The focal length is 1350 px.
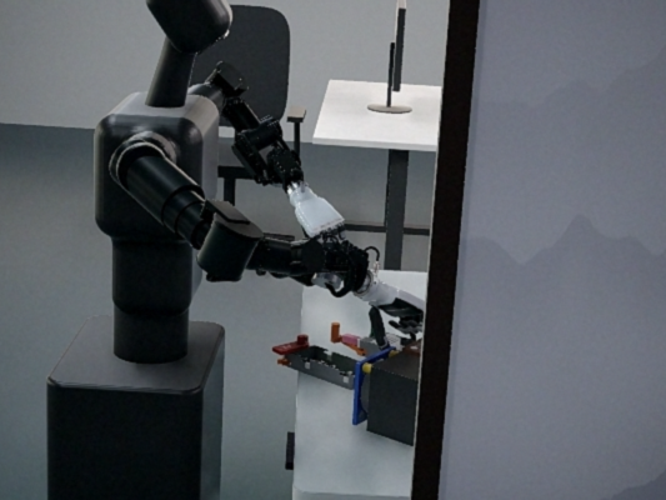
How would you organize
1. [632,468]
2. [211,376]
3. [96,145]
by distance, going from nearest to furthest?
[632,468] < [96,145] < [211,376]

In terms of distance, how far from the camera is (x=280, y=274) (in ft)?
7.572

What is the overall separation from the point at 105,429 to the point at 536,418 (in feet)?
2.997

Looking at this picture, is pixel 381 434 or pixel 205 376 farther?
pixel 205 376

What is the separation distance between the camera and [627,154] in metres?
1.898

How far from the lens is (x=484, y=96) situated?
1.842m

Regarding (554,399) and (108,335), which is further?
(108,335)

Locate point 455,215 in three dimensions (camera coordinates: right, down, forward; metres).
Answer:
(0.170, -0.048, 1.876)

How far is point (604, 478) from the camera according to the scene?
6.708 ft

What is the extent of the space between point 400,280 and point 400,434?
3.032 ft

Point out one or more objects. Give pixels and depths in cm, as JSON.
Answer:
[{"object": "blue square plate", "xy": [361, 418], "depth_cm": 239.2}]

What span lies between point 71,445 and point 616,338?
3.617ft

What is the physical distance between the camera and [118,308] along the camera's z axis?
258.6 cm

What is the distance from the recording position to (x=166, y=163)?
231.0 centimetres

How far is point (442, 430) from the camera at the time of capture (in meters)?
1.968

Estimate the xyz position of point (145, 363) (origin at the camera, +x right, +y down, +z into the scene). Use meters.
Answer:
(-0.365, 0.220, 2.634)

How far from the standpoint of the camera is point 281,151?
9.742 feet

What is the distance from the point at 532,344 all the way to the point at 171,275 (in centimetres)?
83.8
